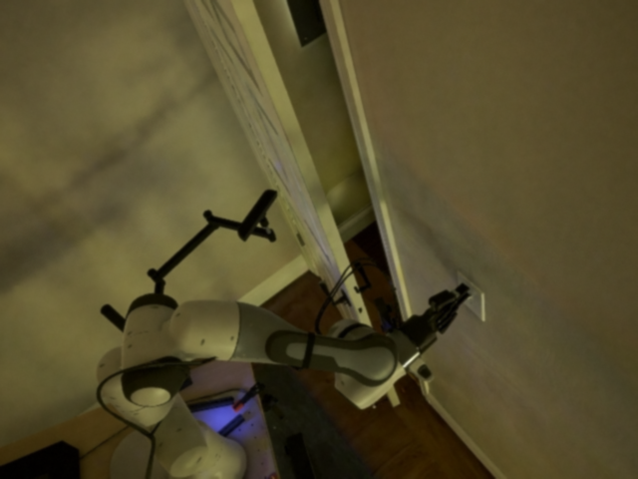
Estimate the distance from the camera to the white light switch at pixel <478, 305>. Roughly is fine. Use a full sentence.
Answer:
Along the camera's viewing axis, the white light switch at pixel <478, 305> is 1.3 meters out.
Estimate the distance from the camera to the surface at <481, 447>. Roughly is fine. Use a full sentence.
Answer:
Along the camera's viewing axis, the surface at <481, 447> is 2.2 meters out.
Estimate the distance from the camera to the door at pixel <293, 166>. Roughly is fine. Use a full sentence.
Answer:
Along the camera's viewing axis, the door at pixel <293, 166> is 1.4 meters out.
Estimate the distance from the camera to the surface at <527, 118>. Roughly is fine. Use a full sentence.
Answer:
Along the camera's viewing axis, the surface at <527, 118> is 0.7 meters out.
